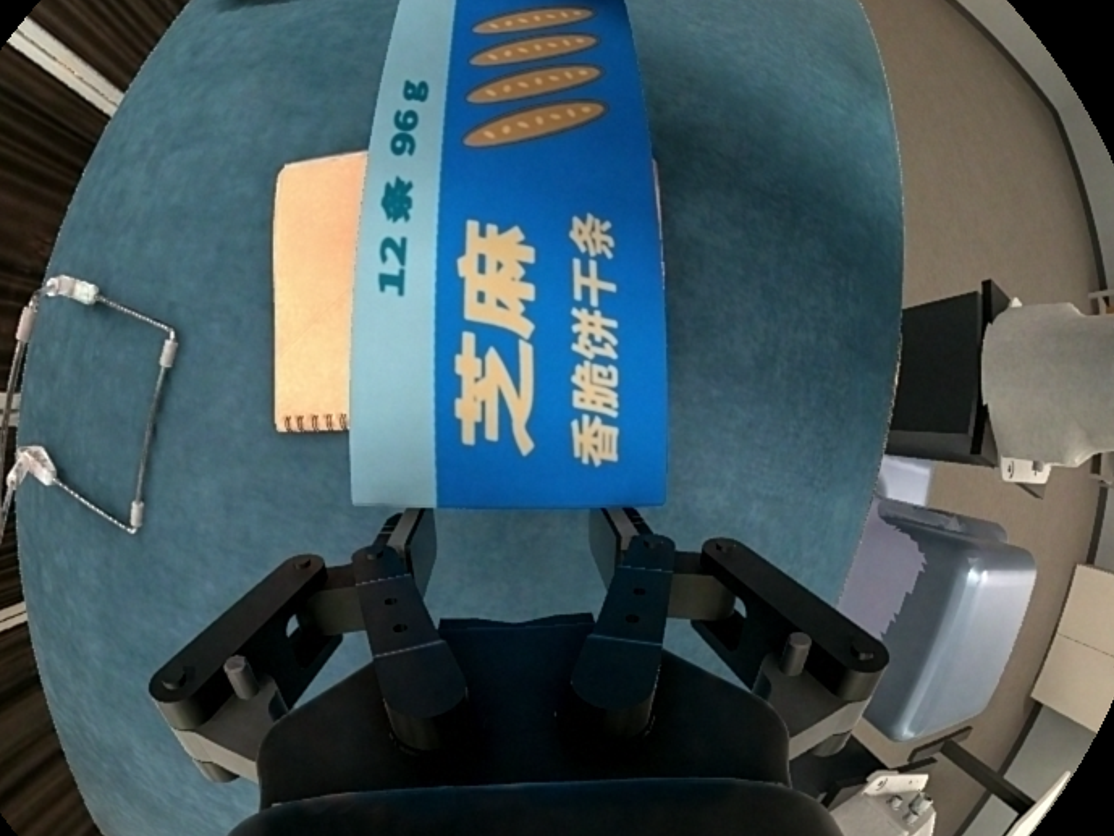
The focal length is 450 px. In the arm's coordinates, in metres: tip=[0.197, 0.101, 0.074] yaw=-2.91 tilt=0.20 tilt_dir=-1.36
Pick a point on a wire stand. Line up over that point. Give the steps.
Wire stand: pixel (26, 460)
Going straight down, the gripper lands at: (510, 486)
Offset right in the image ~ -0.381 m
Offset up in the image ~ 0.023 m
Image right, in the arm's axes = (cos(yaw), sin(yaw)) = (cos(-2.91), sin(-2.91)) = (-0.973, -0.230)
Image up, in the arm's axes = (-sin(yaw), cos(yaw)) = (0.230, -0.973)
Move = offset right * image right + offset up * image up = -0.381 * (-0.973, -0.230) + 0.023 * (0.230, -0.973) = (0.376, 0.065) m
Goal = tip + move = (0.197, 0.101) + (0.376, 0.065) = (0.573, 0.166) m
Length of the move = sqrt(0.376**2 + 0.065**2) = 0.382 m
Lined up before moving (within 0.02 m)? 0.382 >= 0.02, so no
